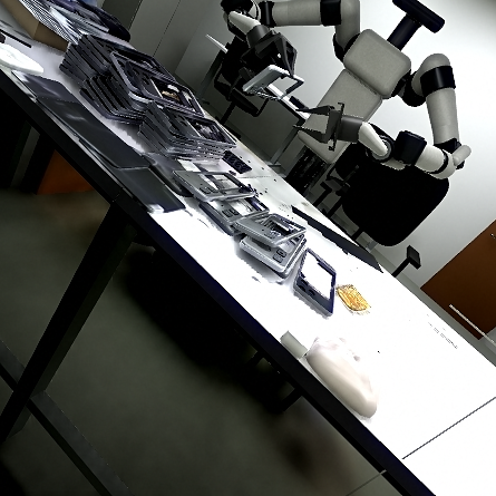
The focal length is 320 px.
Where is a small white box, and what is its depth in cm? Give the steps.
Pixel: (298, 341)
Endpoints: (288, 327), (309, 349)
Apparent span = √((309 - 288)² + (349 - 327)²) = 30 px
Physical span ≈ 3.8 cm
Distance from the camera = focal length · physical span / apparent span = 320 · 3.8 / 30 = 40.5 cm
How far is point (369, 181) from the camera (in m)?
1.947
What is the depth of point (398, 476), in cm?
38.7
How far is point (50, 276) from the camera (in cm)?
111.3
